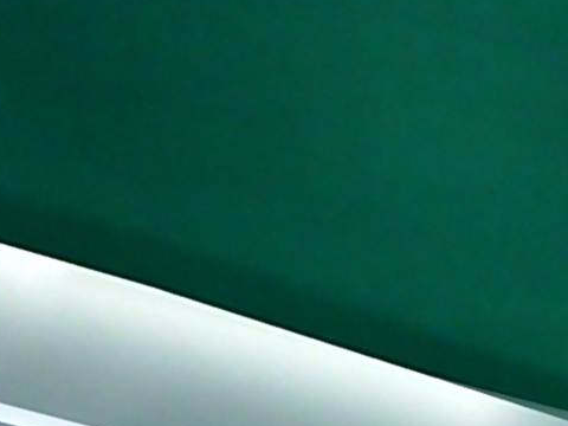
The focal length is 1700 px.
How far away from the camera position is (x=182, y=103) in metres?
0.181

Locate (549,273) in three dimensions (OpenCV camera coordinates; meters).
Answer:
(0.029, 0.007, 0.183)

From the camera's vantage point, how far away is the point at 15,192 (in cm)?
18.3

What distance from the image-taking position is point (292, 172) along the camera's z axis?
182 mm

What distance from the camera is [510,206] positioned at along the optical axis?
0.182m

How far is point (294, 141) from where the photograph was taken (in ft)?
0.596

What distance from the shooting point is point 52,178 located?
0.598 feet

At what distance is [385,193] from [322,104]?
0.012 m

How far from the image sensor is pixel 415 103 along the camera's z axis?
0.181 m

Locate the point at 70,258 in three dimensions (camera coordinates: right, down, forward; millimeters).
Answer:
(-23, 5, 184)

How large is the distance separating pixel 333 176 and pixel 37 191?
0.104 ft

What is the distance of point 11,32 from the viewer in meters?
0.180

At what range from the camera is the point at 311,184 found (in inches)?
7.17

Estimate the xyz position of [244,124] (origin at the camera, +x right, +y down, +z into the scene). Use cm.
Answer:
(-0.4, -0.9, 18.1)
